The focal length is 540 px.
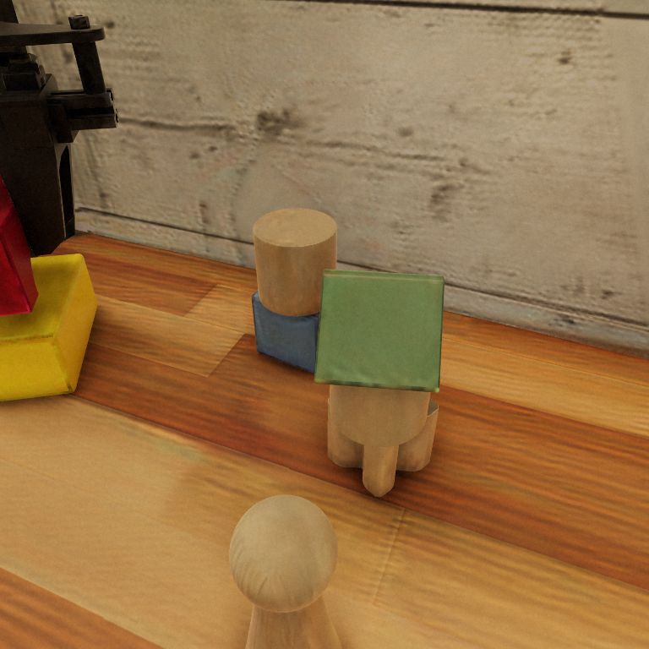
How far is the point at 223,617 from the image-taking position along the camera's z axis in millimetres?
140

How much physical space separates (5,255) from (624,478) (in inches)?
8.01

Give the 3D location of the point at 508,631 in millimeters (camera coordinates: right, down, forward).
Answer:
(46, 77, 137)

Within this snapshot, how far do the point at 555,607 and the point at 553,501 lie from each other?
0.110ft

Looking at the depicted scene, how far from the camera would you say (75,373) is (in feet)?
0.678

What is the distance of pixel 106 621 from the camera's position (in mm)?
139

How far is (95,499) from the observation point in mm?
168

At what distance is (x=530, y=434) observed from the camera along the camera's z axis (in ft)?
0.618

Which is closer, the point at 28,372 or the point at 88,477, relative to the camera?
the point at 88,477

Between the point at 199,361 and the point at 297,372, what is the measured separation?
4.1 centimetres

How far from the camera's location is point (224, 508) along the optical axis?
0.542ft

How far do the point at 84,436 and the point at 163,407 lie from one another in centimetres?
2.8

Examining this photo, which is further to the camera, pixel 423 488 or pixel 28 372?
pixel 28 372

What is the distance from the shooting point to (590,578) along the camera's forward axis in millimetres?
148

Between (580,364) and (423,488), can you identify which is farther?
(580,364)

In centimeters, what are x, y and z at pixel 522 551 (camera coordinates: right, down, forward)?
(5.6, 6.4, 15.4)

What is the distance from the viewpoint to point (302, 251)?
7.03 inches

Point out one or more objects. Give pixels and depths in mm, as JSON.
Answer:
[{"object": "green triangular block", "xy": [376, 351], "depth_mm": 127}, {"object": "wooden cylinder", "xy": [280, 275], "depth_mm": 184}]
